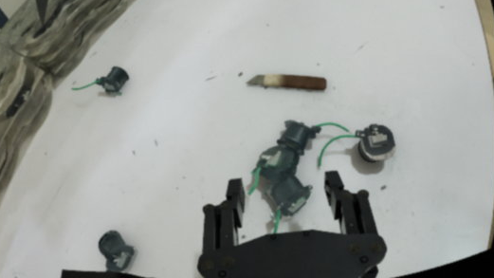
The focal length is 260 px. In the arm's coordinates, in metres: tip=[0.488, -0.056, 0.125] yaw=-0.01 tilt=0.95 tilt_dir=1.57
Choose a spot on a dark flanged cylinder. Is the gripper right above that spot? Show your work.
Dark flanged cylinder: at (283, 163)
Spot straight below the gripper: (284, 197)
Error right in the image ≈ 0.002 m
Error up in the image ≈ 0.031 m
Image right, in the arm's axes = (cos(yaw), sin(yaw)) = (cos(-0.01), sin(-0.01)) = (1.000, -0.010)
Image up, in the arm's axes = (-sin(yaw), cos(yaw)) = (0.010, 1.000)
Move = error right × image right + error up × image up = 0.002 × (1.000, -0.010) + 0.031 × (0.010, 1.000) = (0.002, 0.031) m
Goal = tip + move = (0.488, -0.056) + (0.002, 0.031) = (0.490, -0.025) m
Distance to move = √(0.002² + 0.031²) = 0.031 m
Lined up (within 0.02 m)? 0.031 ≥ 0.02, so no
